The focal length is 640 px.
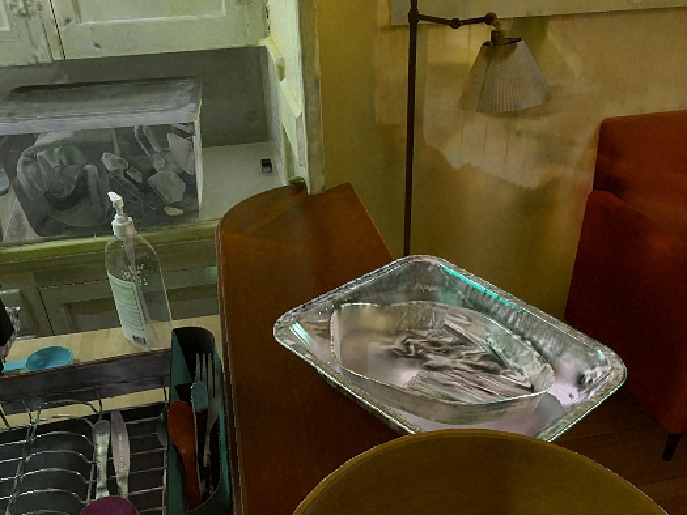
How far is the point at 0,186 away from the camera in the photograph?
137.3cm

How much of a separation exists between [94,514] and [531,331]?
503 mm

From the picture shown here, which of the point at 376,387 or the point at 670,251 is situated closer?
the point at 376,387

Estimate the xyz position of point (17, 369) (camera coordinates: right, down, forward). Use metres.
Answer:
(-0.501, 0.174, 0.986)

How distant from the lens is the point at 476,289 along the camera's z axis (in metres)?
0.79

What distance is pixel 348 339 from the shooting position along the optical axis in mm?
758

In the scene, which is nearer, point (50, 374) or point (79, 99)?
point (50, 374)

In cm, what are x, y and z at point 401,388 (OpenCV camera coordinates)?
(5.6, 12.7, 60.8)

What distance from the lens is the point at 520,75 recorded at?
1755 mm

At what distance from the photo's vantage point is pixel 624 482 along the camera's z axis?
0.42 meters

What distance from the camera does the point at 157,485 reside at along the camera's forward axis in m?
0.78

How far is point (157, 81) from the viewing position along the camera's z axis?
61.59 inches

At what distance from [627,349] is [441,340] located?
1486 mm

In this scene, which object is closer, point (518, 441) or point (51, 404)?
point (518, 441)

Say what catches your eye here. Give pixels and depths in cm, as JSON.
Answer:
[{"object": "clear soap pump bottle", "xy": [139, 305], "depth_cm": 99.1}, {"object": "clear storage box", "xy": [140, 166], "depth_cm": 138.0}, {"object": "floor lamp", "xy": [510, 81], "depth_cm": 175.3}]

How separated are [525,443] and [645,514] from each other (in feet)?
0.29

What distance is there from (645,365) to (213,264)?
52.86 inches

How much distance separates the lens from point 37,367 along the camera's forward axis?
1021mm
